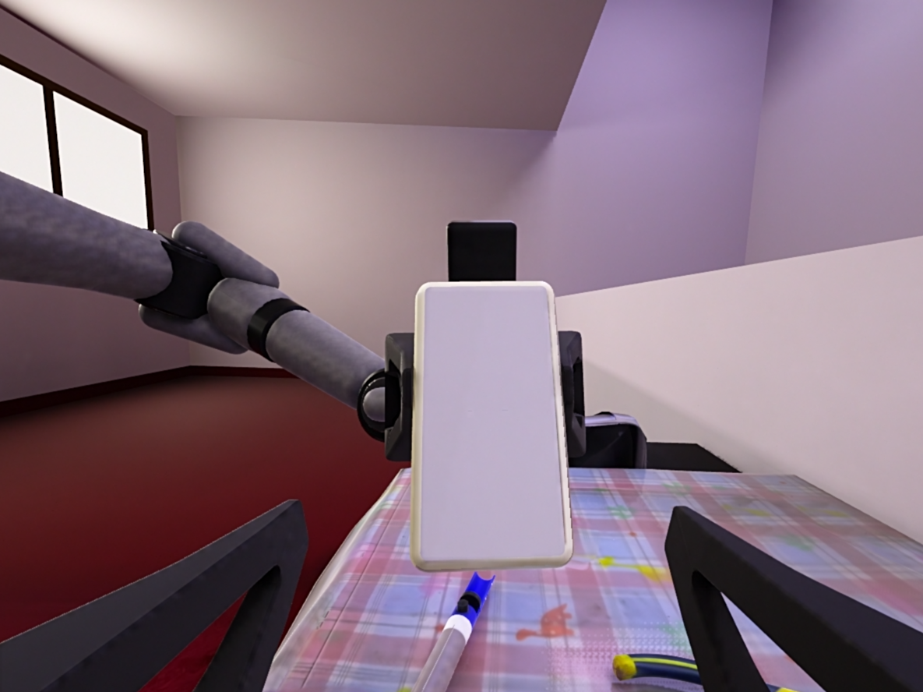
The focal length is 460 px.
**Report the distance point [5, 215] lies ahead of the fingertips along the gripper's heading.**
It's 23.5 cm.

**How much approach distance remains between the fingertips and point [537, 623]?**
Point [537, 623]: 16.5 cm.

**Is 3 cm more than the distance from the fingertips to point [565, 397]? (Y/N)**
N.

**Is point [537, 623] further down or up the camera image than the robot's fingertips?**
In the camera image, point [537, 623] appears further down.

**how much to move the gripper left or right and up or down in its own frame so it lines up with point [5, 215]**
You'd move 32.0 cm to the left and 4.8 cm up.

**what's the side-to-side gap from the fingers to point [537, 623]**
Best guess: 3.7 cm to the right.

